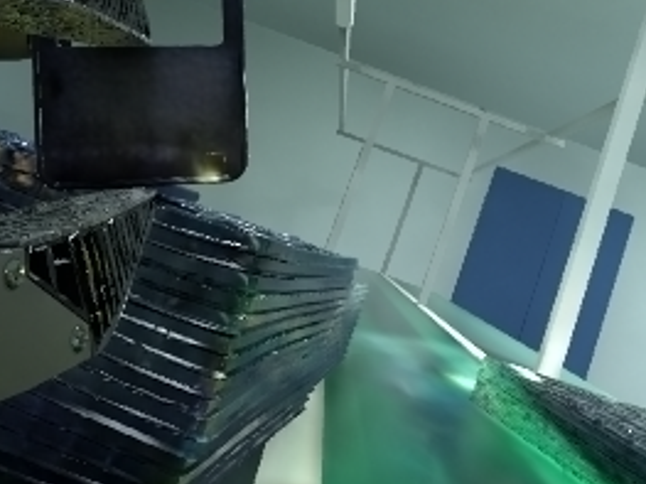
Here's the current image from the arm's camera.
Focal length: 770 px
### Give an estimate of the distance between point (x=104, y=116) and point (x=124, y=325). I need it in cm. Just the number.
26.0

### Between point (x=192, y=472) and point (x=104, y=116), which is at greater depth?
point (x=192, y=472)

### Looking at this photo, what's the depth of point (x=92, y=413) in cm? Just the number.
43.7

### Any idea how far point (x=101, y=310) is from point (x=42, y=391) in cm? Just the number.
30.0

